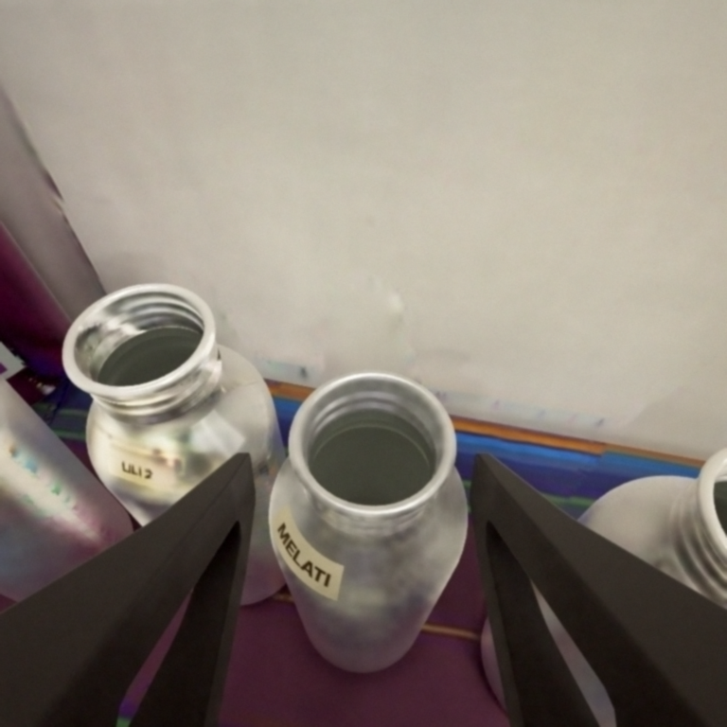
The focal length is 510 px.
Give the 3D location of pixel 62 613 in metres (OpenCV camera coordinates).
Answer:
(-0.033, 0.028, 0.056)

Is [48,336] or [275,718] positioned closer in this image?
[275,718]

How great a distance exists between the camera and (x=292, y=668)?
0.684 feet

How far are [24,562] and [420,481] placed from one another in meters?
0.14

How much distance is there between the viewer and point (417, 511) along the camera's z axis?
104mm

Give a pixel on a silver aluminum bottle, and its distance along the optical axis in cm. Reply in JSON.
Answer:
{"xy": [379, 544], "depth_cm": 11.1}

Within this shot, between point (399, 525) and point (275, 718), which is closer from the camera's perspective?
point (399, 525)

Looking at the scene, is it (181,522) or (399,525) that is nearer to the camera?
(181,522)

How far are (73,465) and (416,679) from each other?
0.524 feet

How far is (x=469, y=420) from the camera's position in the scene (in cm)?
28.1

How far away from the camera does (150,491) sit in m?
0.13

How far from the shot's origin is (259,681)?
0.21m

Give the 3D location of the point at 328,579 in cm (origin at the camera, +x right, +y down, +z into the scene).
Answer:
(-0.8, 4.9, 11.4)

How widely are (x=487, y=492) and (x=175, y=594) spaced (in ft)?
0.20

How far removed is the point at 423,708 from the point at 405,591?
4.79 inches

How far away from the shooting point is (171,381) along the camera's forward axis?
4.35 inches

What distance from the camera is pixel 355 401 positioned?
120 millimetres

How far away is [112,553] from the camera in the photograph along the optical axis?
0.225 feet
